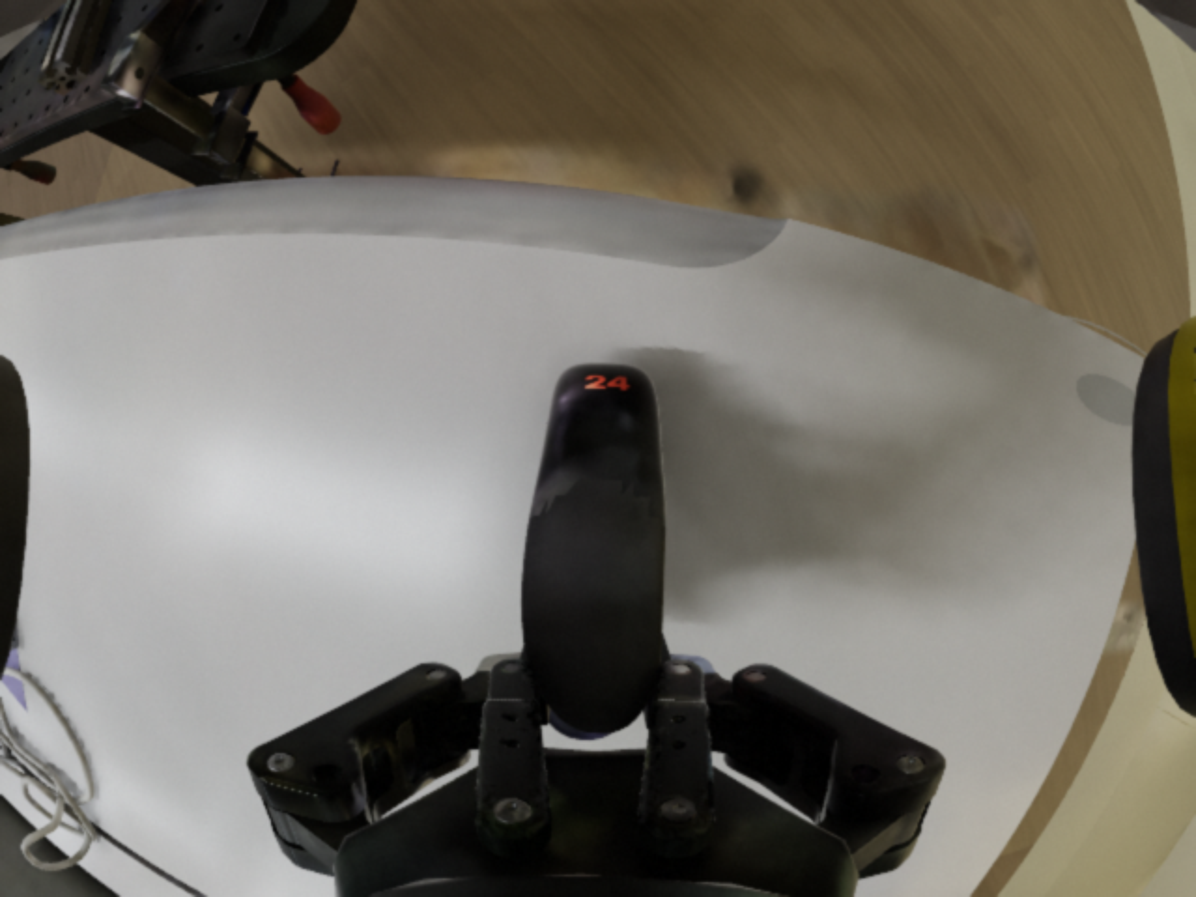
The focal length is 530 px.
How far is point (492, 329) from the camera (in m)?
0.22
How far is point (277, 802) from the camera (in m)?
0.07
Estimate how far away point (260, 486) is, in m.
0.23
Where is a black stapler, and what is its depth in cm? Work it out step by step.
Pixel: (589, 531)
Endpoints: (525, 551), (665, 551)
Span in pixels = 665 − 525 = 140 px
Actual span ≈ 3.9 cm
Distance = focal length × actual span ÷ span in pixels = 530 × 3.9 ÷ 140 = 14.8 cm
